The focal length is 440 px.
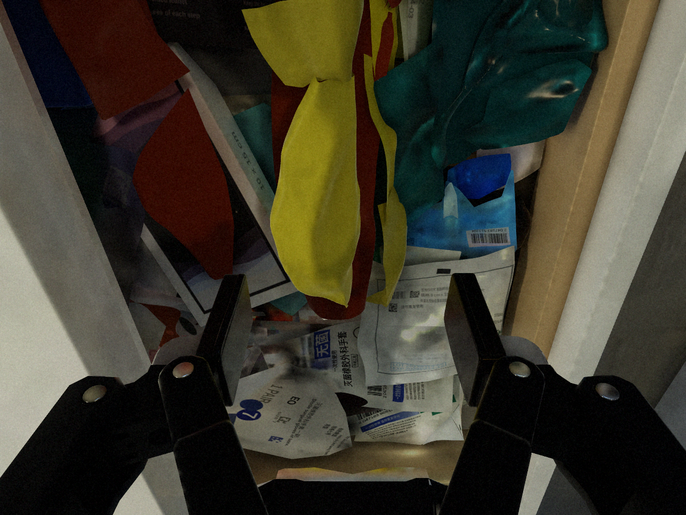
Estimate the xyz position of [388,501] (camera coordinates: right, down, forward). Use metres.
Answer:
(0.009, 0.047, 0.084)

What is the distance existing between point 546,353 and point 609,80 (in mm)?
212

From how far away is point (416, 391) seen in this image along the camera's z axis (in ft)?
1.40

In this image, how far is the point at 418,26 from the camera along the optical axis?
244 millimetres

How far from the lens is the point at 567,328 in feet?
1.07

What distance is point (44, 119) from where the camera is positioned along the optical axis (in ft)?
0.74

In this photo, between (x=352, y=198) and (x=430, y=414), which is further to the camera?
(x=430, y=414)

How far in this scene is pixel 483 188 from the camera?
323 millimetres

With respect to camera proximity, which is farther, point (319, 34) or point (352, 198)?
point (352, 198)

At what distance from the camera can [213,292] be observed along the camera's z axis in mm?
326

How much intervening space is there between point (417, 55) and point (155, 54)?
0.13 m

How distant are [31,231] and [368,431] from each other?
400 millimetres

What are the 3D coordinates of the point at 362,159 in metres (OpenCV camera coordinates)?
(0.012, -0.059, 0.264)

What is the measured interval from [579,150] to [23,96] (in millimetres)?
286

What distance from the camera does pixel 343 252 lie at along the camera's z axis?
24.5 centimetres

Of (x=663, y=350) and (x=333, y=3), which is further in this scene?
(x=663, y=350)

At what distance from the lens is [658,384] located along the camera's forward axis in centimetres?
160.5
